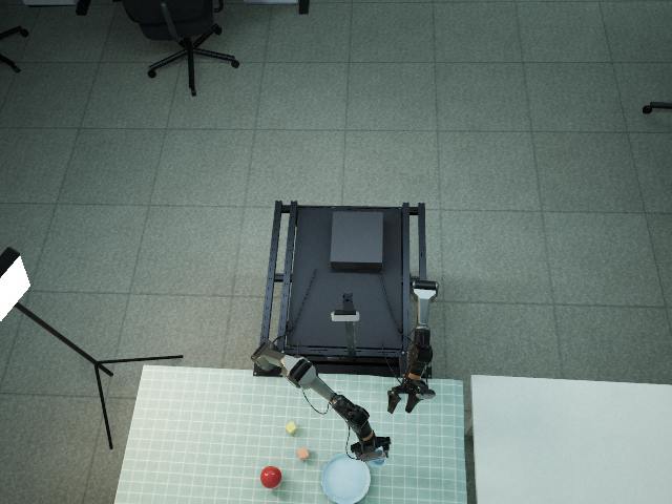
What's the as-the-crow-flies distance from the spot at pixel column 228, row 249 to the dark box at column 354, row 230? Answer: Just about 1.15m.
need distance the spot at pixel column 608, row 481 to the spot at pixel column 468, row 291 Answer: It's about 1.35m.
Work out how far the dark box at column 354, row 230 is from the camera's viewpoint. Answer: 2.69m.
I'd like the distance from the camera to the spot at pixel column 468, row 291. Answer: Roughly 3.39m.
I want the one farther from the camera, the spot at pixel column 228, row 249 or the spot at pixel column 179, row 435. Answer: the spot at pixel column 228, row 249
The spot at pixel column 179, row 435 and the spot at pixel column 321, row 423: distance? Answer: Estimated: 0.56m.
